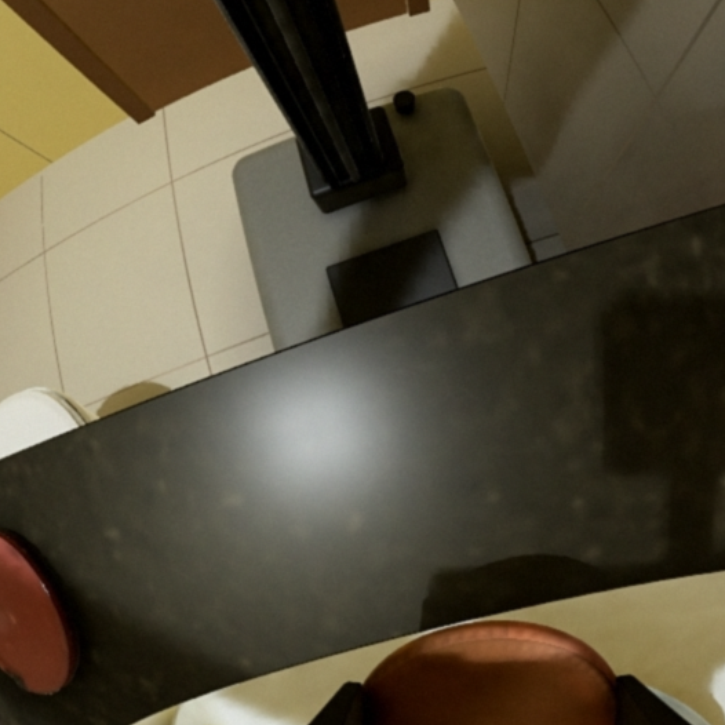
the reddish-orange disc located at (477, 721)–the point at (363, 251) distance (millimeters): 814
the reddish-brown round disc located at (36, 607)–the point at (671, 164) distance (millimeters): 627
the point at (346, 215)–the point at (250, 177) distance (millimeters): 209
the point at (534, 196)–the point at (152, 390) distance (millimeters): 953
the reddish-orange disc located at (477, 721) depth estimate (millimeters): 81
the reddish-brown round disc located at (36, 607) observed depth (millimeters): 143
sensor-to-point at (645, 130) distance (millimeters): 486
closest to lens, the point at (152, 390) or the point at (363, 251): point at (363, 251)
